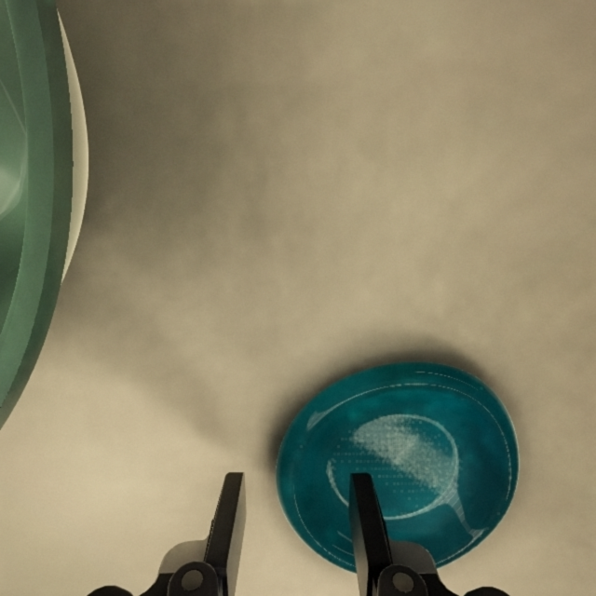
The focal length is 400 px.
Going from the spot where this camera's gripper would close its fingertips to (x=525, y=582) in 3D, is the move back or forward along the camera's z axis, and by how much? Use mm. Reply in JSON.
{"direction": "forward", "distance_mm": 44}

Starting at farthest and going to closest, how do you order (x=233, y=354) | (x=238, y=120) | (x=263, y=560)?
(x=263, y=560) > (x=233, y=354) > (x=238, y=120)

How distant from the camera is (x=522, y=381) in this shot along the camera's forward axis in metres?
0.160

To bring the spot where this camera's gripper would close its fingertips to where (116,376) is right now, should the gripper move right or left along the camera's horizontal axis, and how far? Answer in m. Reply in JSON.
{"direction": "left", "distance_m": 0.069}

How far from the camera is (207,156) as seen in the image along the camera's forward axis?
0.131 metres

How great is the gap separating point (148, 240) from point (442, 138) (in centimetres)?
10.6

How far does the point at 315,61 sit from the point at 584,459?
0.632 ft

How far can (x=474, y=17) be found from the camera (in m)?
0.124

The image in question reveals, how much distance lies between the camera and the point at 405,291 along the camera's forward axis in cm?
14.7

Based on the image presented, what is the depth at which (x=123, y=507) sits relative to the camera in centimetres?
16.7

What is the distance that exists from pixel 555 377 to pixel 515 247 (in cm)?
5.8

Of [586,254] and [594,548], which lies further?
[594,548]

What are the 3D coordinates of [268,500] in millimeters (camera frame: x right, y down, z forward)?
(-13, 87, 169)

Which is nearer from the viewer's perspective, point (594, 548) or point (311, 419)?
point (311, 419)

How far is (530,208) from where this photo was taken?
141 millimetres

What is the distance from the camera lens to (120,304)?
0.470 feet

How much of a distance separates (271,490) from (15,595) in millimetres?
126

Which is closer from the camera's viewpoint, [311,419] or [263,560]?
[311,419]

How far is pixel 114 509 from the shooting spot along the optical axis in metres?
0.167

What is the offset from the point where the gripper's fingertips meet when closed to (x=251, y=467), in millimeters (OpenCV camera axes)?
(-19, -1, 20)

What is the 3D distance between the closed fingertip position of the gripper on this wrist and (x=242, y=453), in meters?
0.030

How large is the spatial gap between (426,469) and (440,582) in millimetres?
65

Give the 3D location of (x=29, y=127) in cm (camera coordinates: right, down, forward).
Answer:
(-3.3, -2.1, 4.9)

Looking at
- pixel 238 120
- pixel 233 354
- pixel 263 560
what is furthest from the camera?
pixel 263 560

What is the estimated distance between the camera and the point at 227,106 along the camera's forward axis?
0.128 m

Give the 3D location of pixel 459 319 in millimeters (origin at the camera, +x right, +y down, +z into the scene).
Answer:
(62, 8, 151)

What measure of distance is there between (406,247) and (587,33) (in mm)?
87
